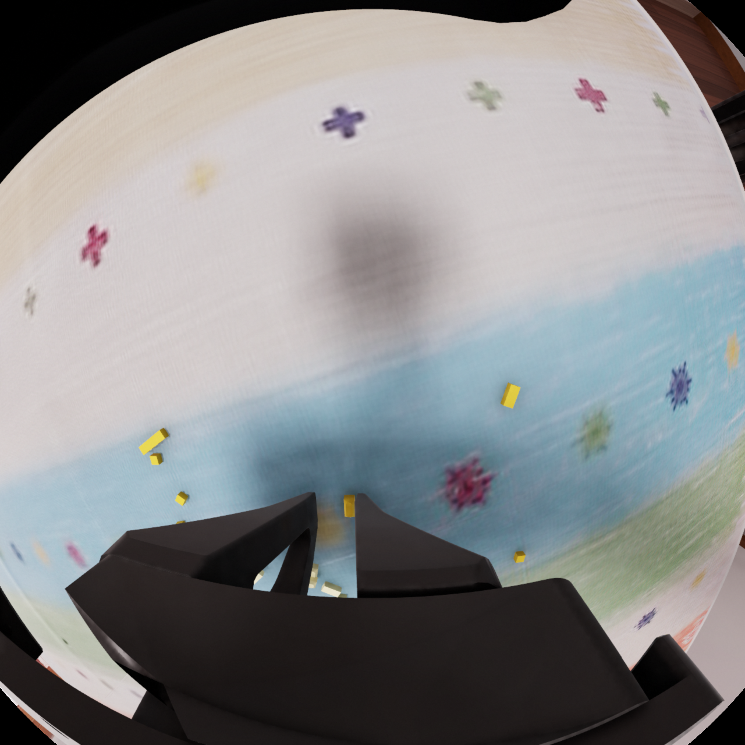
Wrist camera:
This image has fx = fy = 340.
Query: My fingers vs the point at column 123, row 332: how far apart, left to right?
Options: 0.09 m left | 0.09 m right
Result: 0.09 m left
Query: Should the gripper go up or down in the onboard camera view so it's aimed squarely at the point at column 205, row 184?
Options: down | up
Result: up
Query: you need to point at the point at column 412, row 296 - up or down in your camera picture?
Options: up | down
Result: up
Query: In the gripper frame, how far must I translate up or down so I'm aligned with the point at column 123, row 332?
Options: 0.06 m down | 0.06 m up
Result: 0.06 m up
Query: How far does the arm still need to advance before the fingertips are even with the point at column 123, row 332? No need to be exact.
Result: 0.01 m.
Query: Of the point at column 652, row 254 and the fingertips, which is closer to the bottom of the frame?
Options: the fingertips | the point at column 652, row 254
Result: the fingertips
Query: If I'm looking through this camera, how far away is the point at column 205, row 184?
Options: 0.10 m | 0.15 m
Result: 0.10 m
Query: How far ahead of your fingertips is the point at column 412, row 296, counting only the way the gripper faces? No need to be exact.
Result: 0.01 m.
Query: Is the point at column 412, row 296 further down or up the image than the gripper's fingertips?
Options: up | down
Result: up
